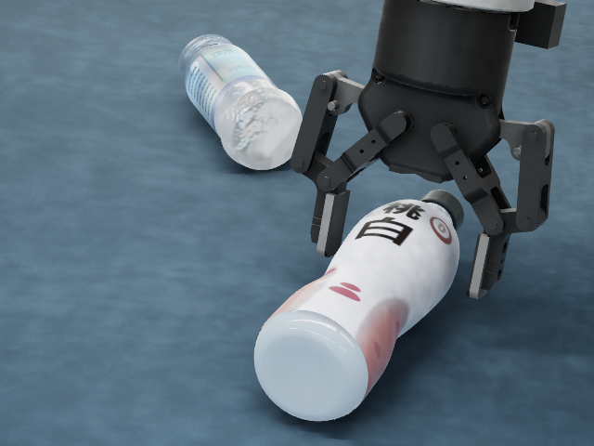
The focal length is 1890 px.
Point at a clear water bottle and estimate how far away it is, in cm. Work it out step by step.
Position in the image: (227, 81)
Endpoints: (217, 134), (270, 80)
Span in pixels = sqrt((270 - 217)^2 + (134 - 80)^2) = 76 px
Physical span ≈ 5.1 cm
Depth = focal length * physical span / span in pixels = 1890 * 5.1 / 76 = 126.8 cm
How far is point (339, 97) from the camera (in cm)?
107.0
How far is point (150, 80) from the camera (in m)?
1.366
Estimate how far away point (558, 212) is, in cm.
122.6
